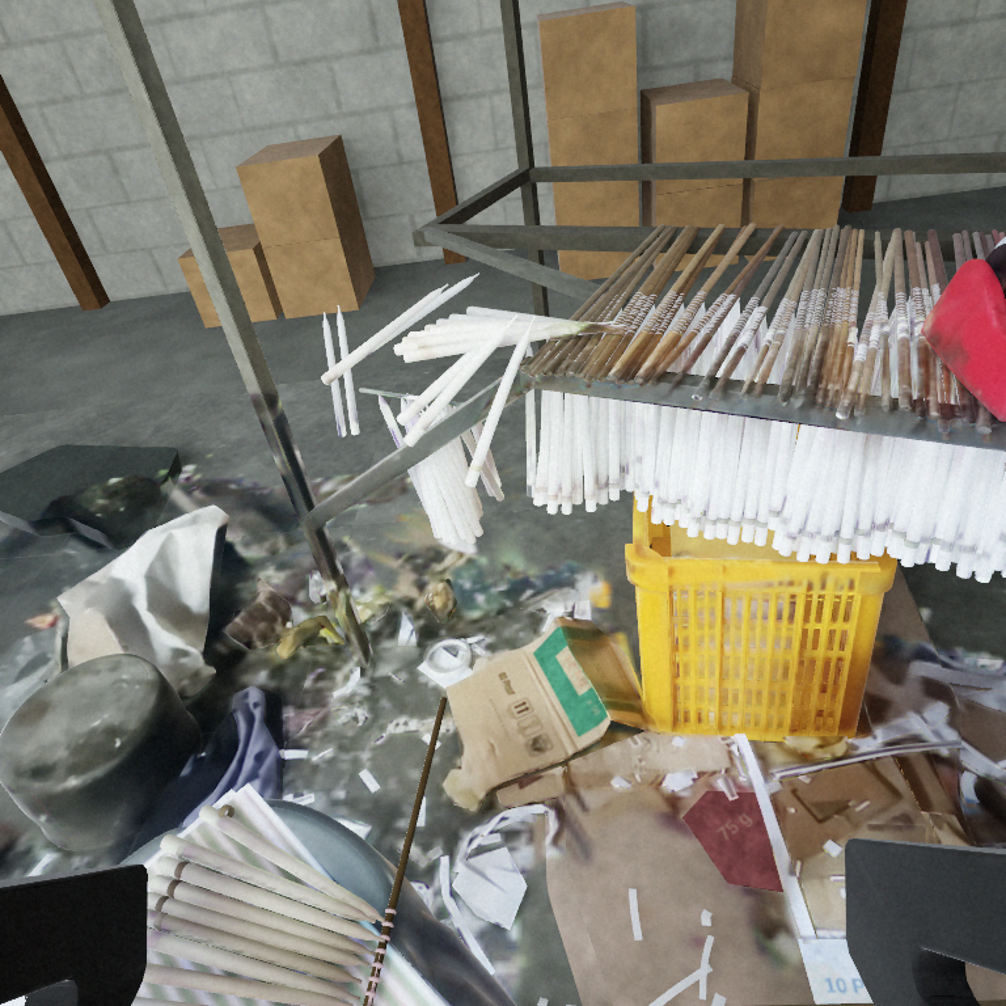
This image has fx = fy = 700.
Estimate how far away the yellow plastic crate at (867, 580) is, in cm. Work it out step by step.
Physical size ≈ 31.5 cm
Opposite edges: (636, 608), (871, 660)
Apparent size = sqrt((871 - 636)^2 + (660 - 608)^2) = 241 px
Depth = focal length * physical size / apparent size = 700 * 31.5 / 241 = 91.5 cm
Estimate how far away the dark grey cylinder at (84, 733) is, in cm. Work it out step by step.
Physical size ≈ 26.7 cm
Opposite edges: (44, 684), (149, 812)
Apparent size = sqrt((149 - 44)^2 + (812 - 684)^2) = 166 px
Depth = focal length * physical size / apparent size = 700 * 26.7 / 166 = 112.6 cm
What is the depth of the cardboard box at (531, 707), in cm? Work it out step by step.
Physical size ≈ 30.5 cm
Opposite edges: (458, 740), (631, 665)
Apparent size = sqrt((631 - 458)^2 + (740 - 665)^2) = 189 px
Depth = focal length * physical size / apparent size = 700 * 30.5 / 189 = 113.0 cm
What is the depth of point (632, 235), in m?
1.037
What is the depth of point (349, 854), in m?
0.571
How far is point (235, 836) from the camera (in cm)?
58.0
